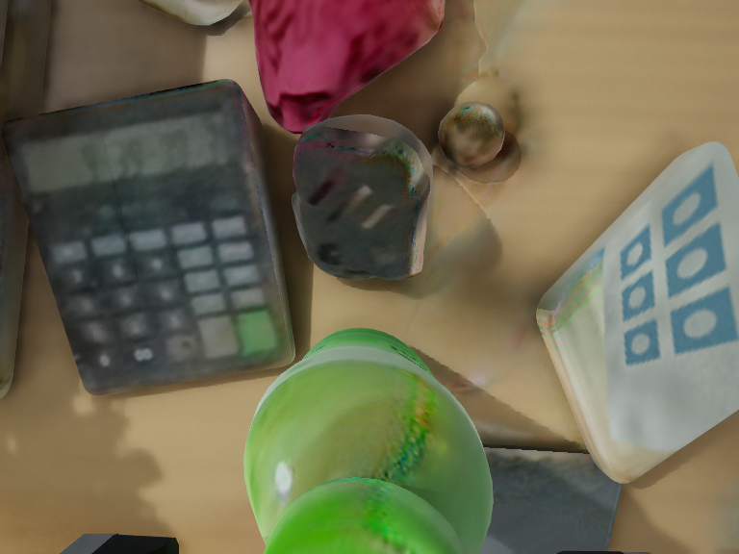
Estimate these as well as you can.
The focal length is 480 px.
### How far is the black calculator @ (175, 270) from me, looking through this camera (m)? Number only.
0.254

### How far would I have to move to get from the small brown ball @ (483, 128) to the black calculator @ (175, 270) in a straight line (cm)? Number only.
18.1

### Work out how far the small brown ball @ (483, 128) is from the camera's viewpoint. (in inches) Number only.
10.1

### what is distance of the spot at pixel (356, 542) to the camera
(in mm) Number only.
66

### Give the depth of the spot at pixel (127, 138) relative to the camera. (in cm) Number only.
23.9

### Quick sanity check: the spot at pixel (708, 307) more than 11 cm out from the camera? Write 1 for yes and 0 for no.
1

